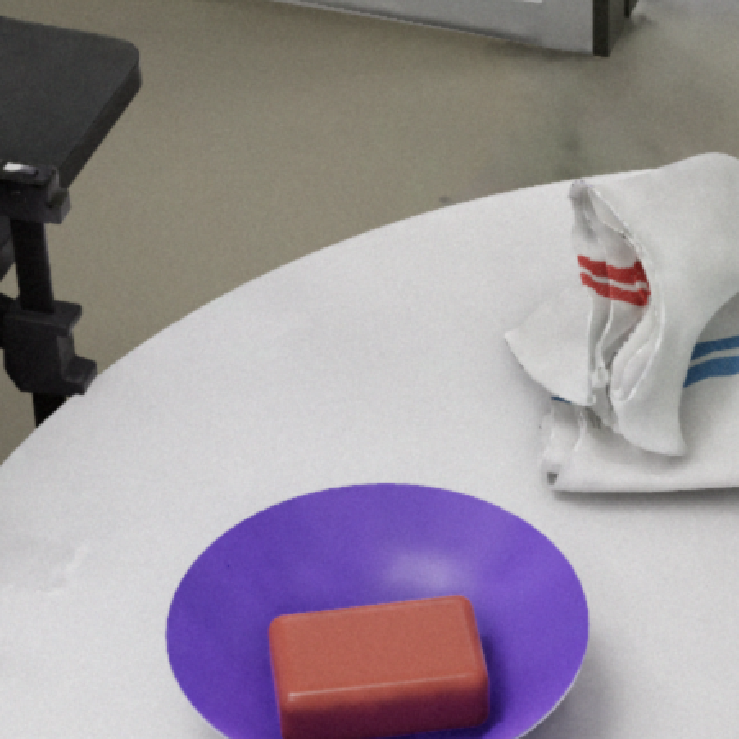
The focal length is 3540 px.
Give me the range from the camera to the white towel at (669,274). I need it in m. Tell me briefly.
1.78 metres or so.
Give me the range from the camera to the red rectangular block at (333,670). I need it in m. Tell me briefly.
1.67 metres or so.
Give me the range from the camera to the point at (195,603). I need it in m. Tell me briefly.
1.70 metres or so.
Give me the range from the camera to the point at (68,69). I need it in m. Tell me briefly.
1.99 metres or so.
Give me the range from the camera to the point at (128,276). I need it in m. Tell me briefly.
3.18 metres or so.
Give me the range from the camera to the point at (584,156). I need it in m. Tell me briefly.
3.30 metres or so.
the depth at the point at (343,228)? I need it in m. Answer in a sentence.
Its depth is about 3.22 metres.
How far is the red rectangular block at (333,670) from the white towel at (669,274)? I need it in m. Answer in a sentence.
It's about 0.27 metres.
